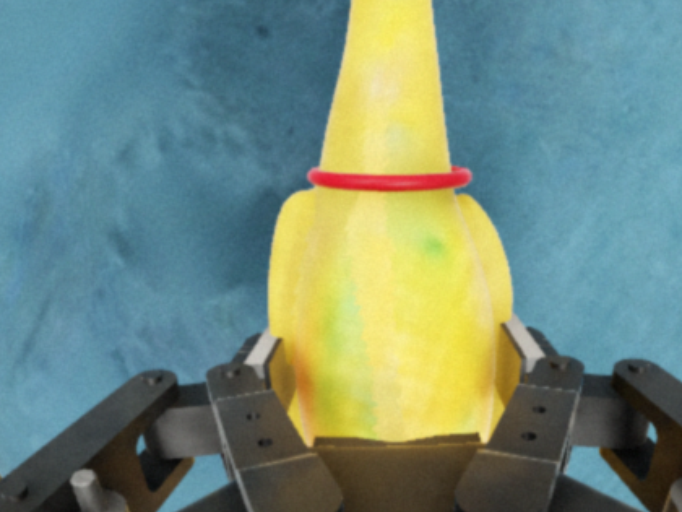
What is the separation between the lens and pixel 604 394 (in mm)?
97

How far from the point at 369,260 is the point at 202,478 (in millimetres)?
211

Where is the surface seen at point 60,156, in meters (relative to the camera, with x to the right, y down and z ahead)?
(-0.149, -0.049, 0.225)

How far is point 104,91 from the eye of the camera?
0.708 feet

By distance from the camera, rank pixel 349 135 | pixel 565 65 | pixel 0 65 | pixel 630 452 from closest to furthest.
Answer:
1. pixel 630 452
2. pixel 349 135
3. pixel 565 65
4. pixel 0 65

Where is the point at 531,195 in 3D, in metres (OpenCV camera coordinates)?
(0.087, -0.027, 0.208)

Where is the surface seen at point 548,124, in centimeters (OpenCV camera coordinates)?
(9.3, -5.9, 20.0)

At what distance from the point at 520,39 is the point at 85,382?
293 millimetres

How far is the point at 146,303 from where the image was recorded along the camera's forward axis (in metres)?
0.237

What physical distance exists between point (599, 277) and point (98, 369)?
271 millimetres

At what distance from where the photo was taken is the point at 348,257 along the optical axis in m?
0.119

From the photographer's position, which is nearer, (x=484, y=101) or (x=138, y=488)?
(x=138, y=488)

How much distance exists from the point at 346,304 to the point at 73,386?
0.725 ft

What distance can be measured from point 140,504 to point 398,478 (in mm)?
57

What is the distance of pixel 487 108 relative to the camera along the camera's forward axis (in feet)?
0.661

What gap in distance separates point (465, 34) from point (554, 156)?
0.069 metres

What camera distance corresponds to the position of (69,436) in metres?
0.082

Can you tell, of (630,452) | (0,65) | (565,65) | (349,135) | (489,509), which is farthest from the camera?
(0,65)

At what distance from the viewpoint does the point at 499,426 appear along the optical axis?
0.075m

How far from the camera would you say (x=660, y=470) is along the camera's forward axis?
0.077 meters

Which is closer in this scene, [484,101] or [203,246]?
[484,101]

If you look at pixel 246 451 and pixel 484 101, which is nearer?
pixel 246 451

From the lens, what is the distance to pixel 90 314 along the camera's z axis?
242mm
